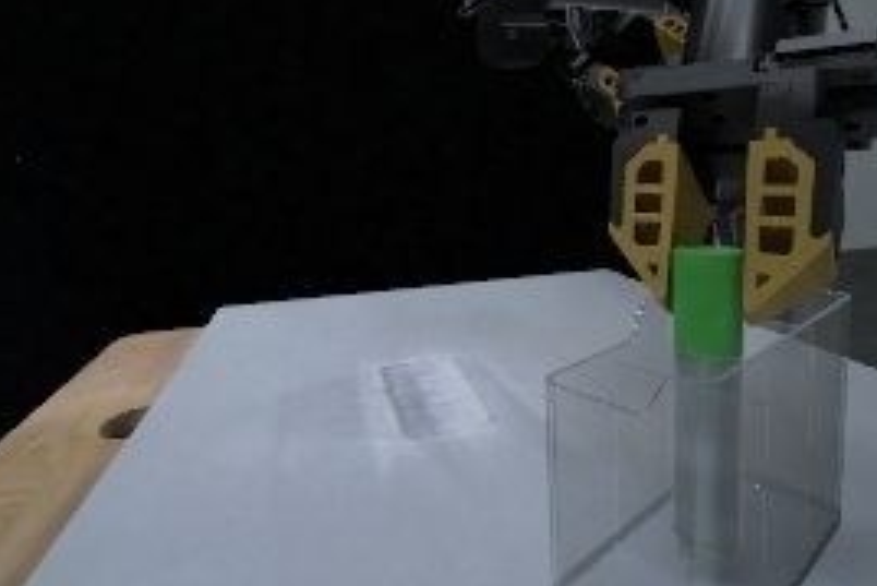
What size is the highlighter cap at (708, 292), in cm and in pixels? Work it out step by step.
Real span ≈ 4.0 cm
Edges: (708, 246), (708, 356)
Apparent span = 356 - 246 = 110 px
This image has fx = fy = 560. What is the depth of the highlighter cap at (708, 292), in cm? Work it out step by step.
Depth = focal length * real span / apparent span = 560 * 4.0 / 110 = 20.4 cm
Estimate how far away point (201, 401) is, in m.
0.391
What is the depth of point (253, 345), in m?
0.508
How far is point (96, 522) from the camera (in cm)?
26.0
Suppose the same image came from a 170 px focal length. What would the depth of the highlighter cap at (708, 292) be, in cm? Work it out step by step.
Depth = focal length * real span / apparent span = 170 * 4.0 / 110 = 6.2 cm
